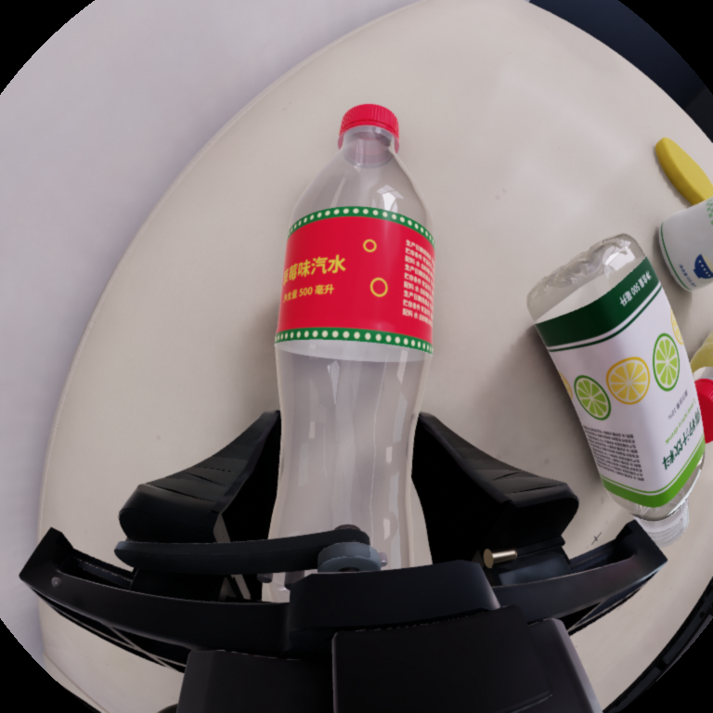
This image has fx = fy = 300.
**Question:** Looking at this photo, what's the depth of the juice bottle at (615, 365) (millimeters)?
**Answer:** 89

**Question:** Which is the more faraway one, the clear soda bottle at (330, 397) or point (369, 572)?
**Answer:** clear soda bottle at (330, 397)

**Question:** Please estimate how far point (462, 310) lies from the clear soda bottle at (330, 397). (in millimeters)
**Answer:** 92

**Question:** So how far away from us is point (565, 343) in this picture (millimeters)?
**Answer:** 113

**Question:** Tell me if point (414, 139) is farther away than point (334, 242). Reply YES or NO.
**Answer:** YES.

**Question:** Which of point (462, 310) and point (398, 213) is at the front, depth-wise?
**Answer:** point (398, 213)

